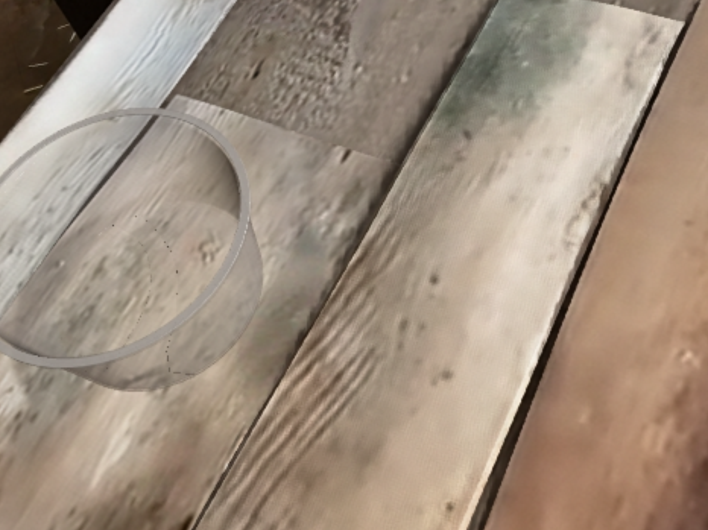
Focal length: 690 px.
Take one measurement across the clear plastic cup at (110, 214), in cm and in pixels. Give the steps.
Physical size ~ 12.7 cm
Endpoints: (110, 110), (110, 388)
Apparent size = 388 - 110 = 278 px
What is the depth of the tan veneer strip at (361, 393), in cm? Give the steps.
Physical size ~ 9.8 cm
Endpoints: (288, 362), (498, 452)
Apparent size = sqrt((498 - 288)**2 + (452 - 362)**2) = 228 px
Depth = focal length * physical size / apparent size = 690 * 9.8 / 228 = 29.7 cm
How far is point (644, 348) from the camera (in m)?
0.280
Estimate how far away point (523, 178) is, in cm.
32.9
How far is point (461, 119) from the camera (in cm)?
34.9
